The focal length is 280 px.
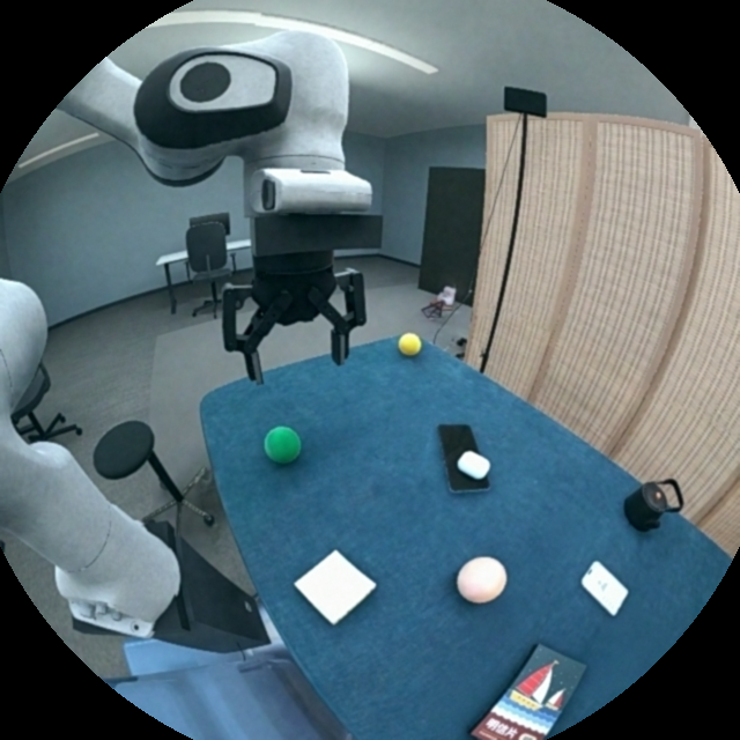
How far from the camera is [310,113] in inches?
5.65

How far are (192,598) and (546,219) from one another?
4.984 feet

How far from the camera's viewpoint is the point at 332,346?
316 mm

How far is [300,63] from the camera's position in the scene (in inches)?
4.46

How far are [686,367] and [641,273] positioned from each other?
357 millimetres

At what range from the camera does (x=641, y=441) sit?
68.7 cm

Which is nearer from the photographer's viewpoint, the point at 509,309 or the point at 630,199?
the point at 630,199

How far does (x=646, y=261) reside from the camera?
0.577 meters

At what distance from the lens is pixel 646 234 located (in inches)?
21.32

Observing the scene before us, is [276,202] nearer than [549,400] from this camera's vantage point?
Yes

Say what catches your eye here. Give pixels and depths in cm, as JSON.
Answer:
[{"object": "white earbud case", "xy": [468, 459], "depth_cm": 45.3}, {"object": "black phone", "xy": [449, 435], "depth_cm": 53.2}, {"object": "black kettle", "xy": [639, 512], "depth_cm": 30.3}, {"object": "black tripod stand", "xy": [539, 106], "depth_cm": 54.5}, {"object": "pink ball", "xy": [478, 578], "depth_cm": 25.2}, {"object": "stool", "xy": [120, 442], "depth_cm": 74.5}]

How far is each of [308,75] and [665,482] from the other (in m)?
0.803

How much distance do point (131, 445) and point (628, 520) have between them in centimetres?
143.0

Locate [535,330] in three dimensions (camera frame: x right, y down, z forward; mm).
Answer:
(757, -182, 1128)

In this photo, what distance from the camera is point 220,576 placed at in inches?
15.57

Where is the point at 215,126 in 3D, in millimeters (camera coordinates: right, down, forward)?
(-95, -151, 109)

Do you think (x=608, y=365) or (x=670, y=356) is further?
(x=608, y=365)

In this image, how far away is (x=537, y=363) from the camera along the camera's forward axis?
1.158m
